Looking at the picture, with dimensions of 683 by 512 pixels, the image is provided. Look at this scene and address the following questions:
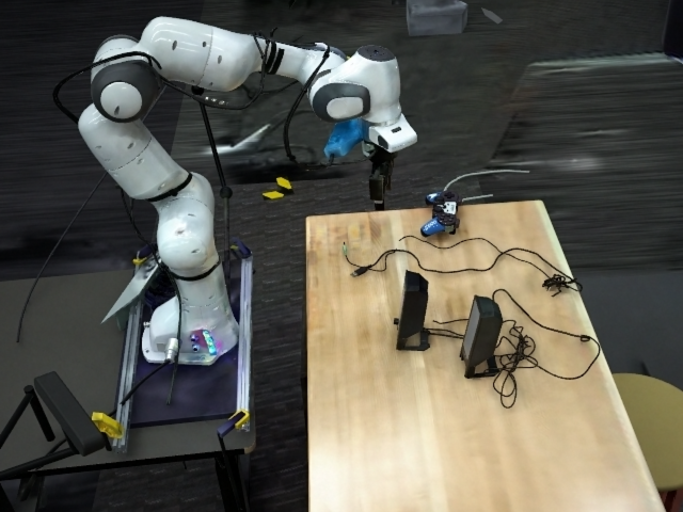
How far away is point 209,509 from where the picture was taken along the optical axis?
251.3 centimetres

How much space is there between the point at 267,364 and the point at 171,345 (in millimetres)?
1242

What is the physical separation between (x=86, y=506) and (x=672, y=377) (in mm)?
2014

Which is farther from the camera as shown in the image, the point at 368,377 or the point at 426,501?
the point at 368,377

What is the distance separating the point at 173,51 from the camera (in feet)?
4.607

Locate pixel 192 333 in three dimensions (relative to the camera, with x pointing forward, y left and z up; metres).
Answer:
(1.774, 0.326, -0.169)

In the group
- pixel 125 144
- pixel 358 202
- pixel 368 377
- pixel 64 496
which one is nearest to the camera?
pixel 125 144

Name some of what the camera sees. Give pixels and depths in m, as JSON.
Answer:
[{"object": "flat pale panel", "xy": [146, 275], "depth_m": 1.969}]

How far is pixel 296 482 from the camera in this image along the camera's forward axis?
2.574 metres

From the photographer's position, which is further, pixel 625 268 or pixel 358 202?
pixel 358 202

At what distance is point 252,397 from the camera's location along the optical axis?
1754 millimetres

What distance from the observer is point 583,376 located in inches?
62.46

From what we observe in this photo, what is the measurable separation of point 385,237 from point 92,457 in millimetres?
825

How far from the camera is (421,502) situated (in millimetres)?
1388

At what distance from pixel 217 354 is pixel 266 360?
1193mm

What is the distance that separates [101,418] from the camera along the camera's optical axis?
1.592 m

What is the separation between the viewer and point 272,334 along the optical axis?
10.144ft

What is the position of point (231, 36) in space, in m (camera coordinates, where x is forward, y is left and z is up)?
(1.452, 0.198, 0.393)
